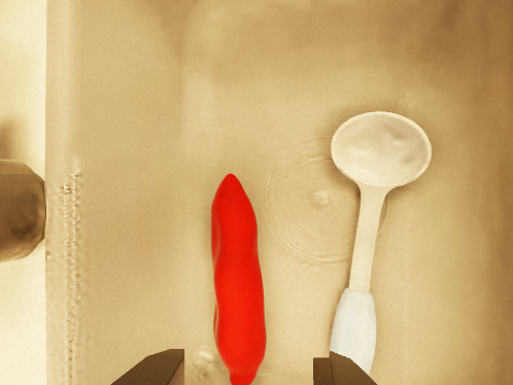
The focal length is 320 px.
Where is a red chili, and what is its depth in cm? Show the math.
Position in the image: (229, 270)
Edges: (213, 283), (262, 281)
Apparent span = sqrt((262 - 213)**2 + (283 - 281)**2) = 49 px
Physical span ~ 2.3 cm
Distance = focal length * physical span / apparent span = 320 * 2.3 / 49 = 15.0 cm
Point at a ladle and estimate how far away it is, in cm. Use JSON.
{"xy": [374, 136], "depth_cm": 13.7}
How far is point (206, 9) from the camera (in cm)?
16.5
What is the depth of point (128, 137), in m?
0.135
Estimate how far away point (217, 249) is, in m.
0.148
